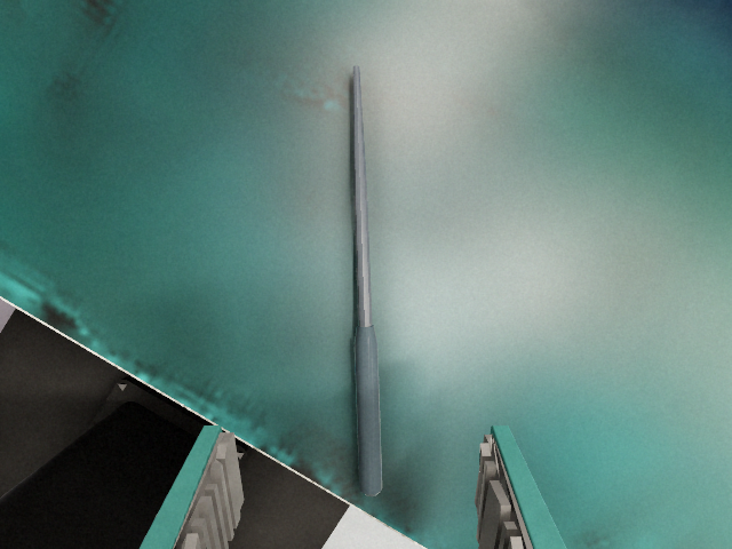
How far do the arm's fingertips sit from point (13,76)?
The gap is 6.0 inches.

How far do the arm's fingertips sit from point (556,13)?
The gap is 5.9 inches.

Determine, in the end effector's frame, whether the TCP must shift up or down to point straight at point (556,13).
Move the gripper up.

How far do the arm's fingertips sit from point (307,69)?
The gap is 4.6 inches.

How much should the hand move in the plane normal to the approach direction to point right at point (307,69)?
Move 0.6 inches left and 3.5 inches up.

